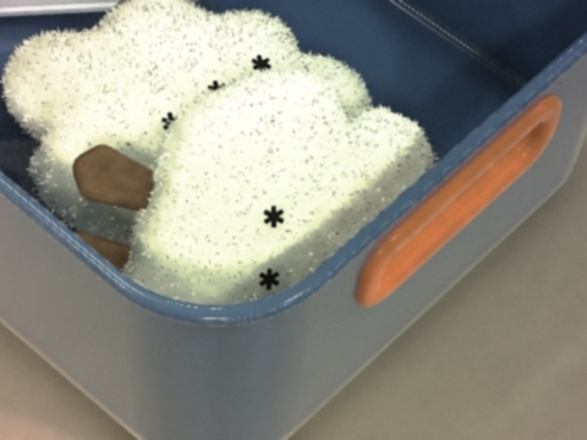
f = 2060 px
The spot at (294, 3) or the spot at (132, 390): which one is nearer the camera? the spot at (132, 390)
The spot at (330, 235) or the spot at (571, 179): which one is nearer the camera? the spot at (330, 235)
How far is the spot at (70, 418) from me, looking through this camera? 59.5 cm
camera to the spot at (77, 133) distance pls 60.3 cm
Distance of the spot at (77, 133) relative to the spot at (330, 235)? 8.7 cm
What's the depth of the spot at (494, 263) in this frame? 63.2 cm
